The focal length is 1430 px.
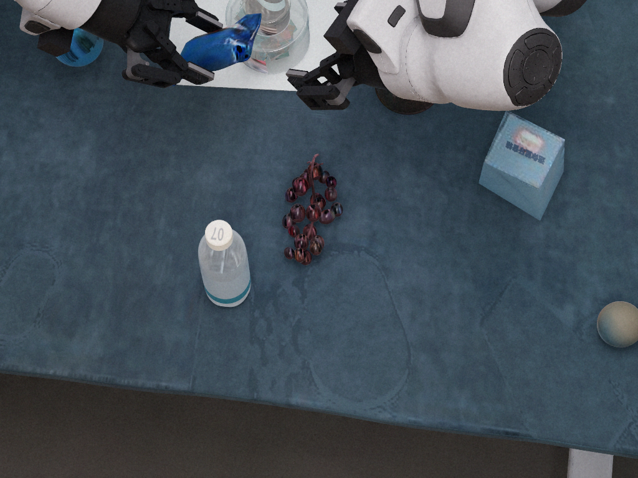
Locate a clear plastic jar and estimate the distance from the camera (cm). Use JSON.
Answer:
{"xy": [275, 63], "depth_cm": 178.3}

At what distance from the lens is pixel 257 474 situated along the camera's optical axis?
94.35 inches

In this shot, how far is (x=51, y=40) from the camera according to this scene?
149.4 cm

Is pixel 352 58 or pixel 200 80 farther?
pixel 200 80

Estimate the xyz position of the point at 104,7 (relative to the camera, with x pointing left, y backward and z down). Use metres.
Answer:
(0.217, -1.446, -0.234)

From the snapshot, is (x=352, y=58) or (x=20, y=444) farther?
(x=20, y=444)

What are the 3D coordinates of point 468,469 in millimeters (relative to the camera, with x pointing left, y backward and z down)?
(-249, -2387, 385)

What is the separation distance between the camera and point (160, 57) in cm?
152.4

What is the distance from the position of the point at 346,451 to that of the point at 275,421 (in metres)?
0.130

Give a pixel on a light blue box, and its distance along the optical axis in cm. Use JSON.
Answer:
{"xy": [536, 167], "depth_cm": 167.4}

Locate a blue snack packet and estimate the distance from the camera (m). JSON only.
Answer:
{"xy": [220, 54], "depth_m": 1.532}

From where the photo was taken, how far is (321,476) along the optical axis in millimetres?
2392

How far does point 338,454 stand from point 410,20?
1.202 m

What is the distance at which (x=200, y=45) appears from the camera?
1.556m

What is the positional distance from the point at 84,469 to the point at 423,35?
1.325 m

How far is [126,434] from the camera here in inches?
95.48

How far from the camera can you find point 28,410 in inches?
96.20

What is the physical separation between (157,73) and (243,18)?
11.6cm

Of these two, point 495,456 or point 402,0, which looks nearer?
point 402,0

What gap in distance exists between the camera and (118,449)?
2.417m
